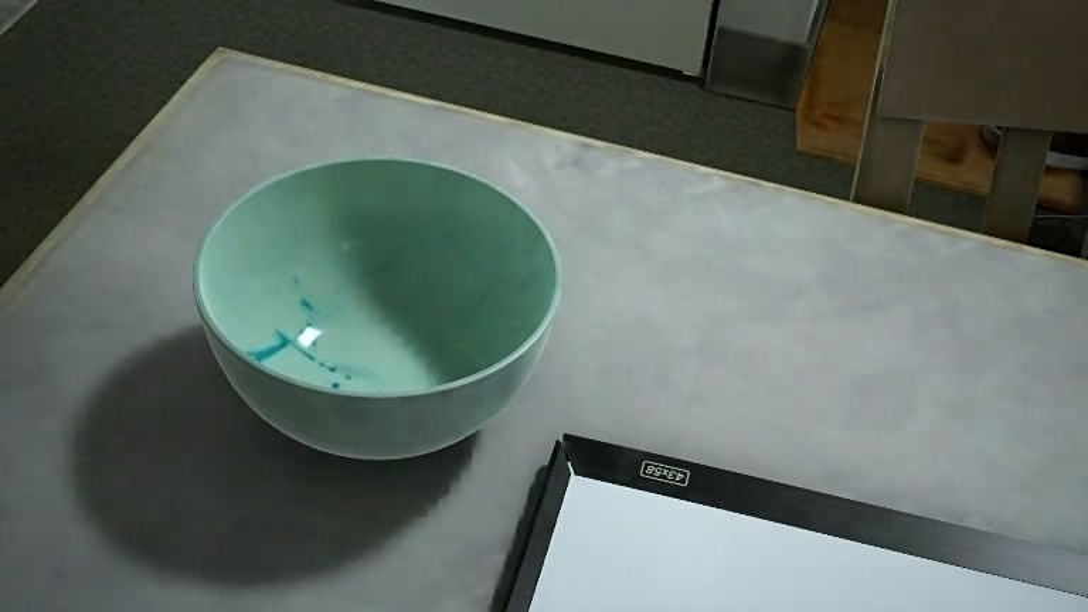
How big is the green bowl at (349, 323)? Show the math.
Actual size ≈ 14.8 cm
Edge pixels: (197, 307), (557, 307)
Apparent size = 557 − 197 = 360 px
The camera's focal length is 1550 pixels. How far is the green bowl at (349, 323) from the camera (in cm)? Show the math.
Distance from the camera = focal length × actual size / apparent size = 1550 × 14.8 / 360 = 63.7 cm
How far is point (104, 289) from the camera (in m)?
0.72
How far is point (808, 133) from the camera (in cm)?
217.2
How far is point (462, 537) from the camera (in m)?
0.63
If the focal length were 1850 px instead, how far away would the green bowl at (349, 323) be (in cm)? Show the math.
Distance from the camera = focal length × actual size / apparent size = 1850 × 14.8 / 360 = 76.1 cm
